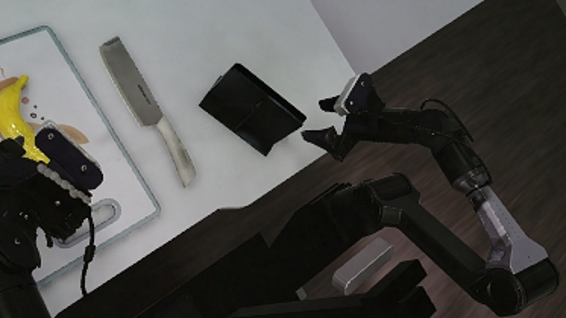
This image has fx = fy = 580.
What is the depth value of the black knife stand at [238, 85]? In metres, please. Number only.
=> 1.013
I need to know which is nearer the camera, the spot at pixel [78, 73] or the spot at pixel [337, 55].
=> spot at pixel [78, 73]
Are the camera and the spot at pixel [43, 146] separated by more than 1 m? True or false?
=> false
What's the distance to the spot at pixel [9, 270] from the camera position? In metres, please. Number only.
=> 0.494
What's the as-the-crow-flies distance from the spot at pixel [260, 50] to the black knife stand at [238, 85]? In metres, please. Number only.
=> 0.183
